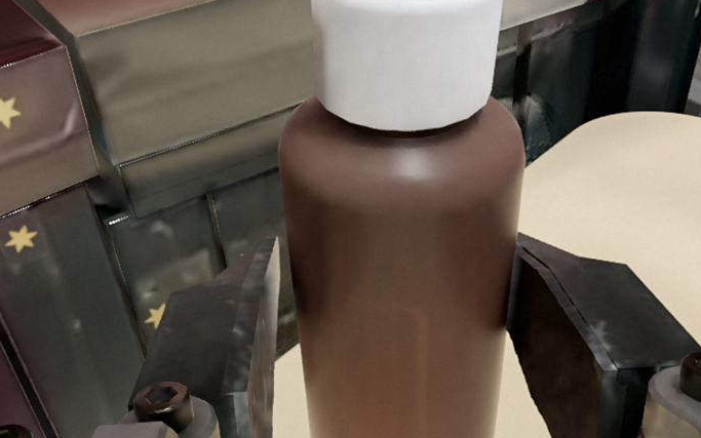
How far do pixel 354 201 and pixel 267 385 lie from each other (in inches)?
1.10

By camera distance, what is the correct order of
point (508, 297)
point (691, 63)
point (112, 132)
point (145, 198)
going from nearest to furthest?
point (508, 297)
point (112, 132)
point (145, 198)
point (691, 63)

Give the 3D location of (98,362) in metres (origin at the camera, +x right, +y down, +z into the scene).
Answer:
(-0.135, 0.077, 0.401)

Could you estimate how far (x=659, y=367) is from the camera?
7.9cm

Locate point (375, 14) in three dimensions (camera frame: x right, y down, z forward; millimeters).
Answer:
(3, -23, 85)

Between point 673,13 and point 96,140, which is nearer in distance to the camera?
point 96,140

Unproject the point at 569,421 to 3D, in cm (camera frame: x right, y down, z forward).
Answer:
(2.7, 2.5, 9.2)

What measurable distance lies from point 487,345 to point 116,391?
34.7cm

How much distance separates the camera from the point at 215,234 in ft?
1.39

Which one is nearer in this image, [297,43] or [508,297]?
[508,297]

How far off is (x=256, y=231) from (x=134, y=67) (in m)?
0.13

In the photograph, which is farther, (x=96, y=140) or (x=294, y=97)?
(x=294, y=97)

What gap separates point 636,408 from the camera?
81 millimetres

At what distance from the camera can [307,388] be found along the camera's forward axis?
5.19 inches

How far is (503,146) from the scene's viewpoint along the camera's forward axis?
0.334ft

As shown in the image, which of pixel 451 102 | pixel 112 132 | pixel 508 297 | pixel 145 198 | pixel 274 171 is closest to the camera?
pixel 451 102

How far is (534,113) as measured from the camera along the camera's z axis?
0.56 m

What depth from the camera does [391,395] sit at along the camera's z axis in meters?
0.12

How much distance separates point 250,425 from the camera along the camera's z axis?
0.08m

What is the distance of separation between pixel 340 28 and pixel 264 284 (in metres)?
0.04

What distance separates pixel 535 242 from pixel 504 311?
0.039 ft

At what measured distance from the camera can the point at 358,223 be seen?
0.319 feet

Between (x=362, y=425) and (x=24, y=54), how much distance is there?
24.9 cm
